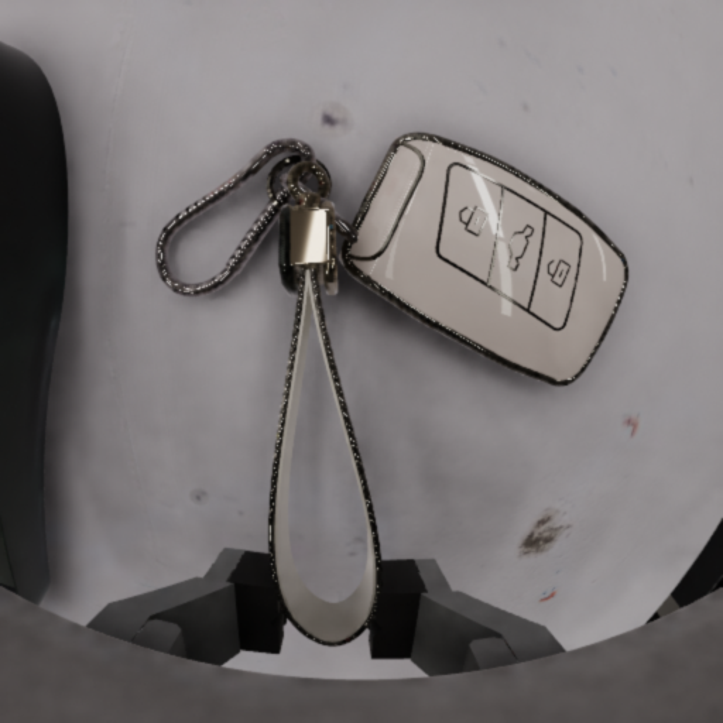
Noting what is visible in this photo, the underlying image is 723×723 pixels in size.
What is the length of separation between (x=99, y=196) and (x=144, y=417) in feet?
0.211

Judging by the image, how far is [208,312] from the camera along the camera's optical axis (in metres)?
0.089

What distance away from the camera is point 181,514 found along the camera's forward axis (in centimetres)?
11.0

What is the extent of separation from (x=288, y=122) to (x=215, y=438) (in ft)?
0.284

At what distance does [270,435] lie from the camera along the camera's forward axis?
0.101 metres

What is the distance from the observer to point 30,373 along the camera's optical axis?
7.8 cm

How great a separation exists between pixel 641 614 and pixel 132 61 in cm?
39.4

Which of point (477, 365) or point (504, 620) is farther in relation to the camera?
point (477, 365)

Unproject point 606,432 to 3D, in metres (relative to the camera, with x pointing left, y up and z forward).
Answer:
(-0.086, -0.025, 0.110)

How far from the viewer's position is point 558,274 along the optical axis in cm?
7.3

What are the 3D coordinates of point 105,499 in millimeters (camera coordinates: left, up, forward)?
(93, -50, 107)

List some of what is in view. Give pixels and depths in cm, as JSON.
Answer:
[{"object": "white key fob", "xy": [487, 232], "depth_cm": 7.0}]

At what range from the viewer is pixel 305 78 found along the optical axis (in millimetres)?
71

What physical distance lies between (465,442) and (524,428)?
0.020 meters

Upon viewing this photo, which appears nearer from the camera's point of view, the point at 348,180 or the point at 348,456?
the point at 348,180

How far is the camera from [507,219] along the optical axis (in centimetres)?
6.9

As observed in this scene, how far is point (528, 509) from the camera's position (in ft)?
0.388

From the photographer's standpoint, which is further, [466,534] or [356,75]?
[466,534]
